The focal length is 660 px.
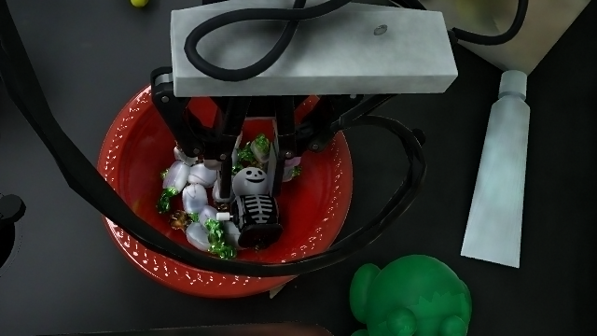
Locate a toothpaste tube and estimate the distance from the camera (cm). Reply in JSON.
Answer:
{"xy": [487, 225], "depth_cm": 50.7}

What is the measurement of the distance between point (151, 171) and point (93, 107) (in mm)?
79

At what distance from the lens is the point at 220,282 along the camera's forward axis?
17.14 inches

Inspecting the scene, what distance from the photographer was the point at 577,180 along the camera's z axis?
0.54 meters

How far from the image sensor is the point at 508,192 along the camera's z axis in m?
0.51

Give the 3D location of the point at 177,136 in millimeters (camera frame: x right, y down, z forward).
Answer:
(-77, -20, 420)

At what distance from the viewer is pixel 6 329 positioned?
18.06 inches

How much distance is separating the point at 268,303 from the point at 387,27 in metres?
0.25

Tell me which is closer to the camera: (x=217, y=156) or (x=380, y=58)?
(x=380, y=58)

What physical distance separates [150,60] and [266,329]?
12.25 inches

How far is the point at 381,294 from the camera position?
432mm

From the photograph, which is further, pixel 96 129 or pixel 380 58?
pixel 96 129

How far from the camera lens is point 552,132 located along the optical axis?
0.55 meters

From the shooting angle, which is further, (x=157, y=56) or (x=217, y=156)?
(x=157, y=56)

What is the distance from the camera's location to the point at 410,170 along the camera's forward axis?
1.138ft

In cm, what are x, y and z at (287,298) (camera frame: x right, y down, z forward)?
(-0.8, 9.5, 48.3)

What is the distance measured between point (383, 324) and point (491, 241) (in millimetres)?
131

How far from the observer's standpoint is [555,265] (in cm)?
50.9
